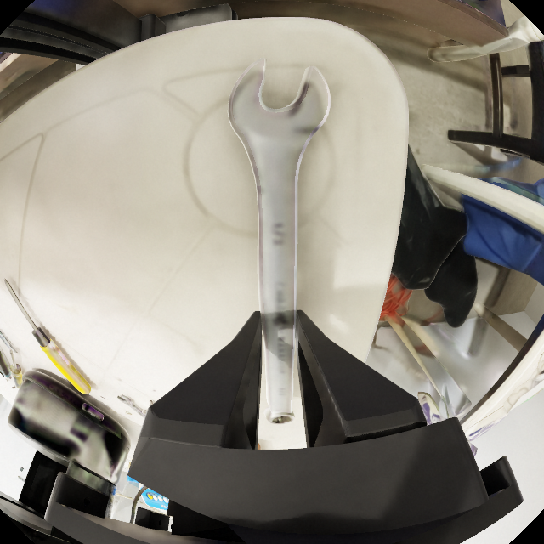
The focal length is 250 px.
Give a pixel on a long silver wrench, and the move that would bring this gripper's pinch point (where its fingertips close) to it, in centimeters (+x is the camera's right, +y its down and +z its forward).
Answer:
[274,150], offset (-0.2, -6.3, -4.4)

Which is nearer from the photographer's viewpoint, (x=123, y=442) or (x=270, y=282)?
(x=270, y=282)

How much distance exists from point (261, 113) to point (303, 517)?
3.95 inches

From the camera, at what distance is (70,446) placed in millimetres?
174

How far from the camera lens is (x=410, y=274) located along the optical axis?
0.850 meters

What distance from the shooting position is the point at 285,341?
11.8cm

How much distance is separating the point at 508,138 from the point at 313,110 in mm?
806

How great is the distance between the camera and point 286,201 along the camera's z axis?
83 mm

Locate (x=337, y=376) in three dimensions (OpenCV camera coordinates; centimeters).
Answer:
(1.6, 2.6, 5.7)

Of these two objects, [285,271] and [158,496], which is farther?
[158,496]

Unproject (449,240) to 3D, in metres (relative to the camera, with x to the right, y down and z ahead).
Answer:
(0.680, -0.122, 0.780)

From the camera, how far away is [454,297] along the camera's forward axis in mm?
905

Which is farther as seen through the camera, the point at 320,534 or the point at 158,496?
the point at 158,496

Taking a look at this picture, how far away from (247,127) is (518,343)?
133.3 centimetres

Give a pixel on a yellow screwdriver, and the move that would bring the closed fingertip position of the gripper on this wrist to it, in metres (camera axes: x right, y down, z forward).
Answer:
[37,334], offset (-0.233, 0.038, 0.043)

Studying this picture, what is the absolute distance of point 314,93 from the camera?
0.209 ft

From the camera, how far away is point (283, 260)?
95 mm

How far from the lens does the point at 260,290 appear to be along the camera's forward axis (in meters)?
0.103

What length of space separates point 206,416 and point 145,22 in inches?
26.96
